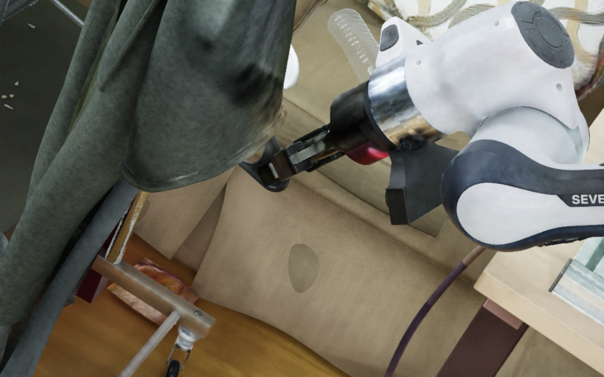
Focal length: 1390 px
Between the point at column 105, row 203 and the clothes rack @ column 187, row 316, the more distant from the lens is the clothes rack @ column 187, row 316.
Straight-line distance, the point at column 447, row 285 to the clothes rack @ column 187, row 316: 0.69 m.
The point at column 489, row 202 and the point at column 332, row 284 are 1.12 m apart.
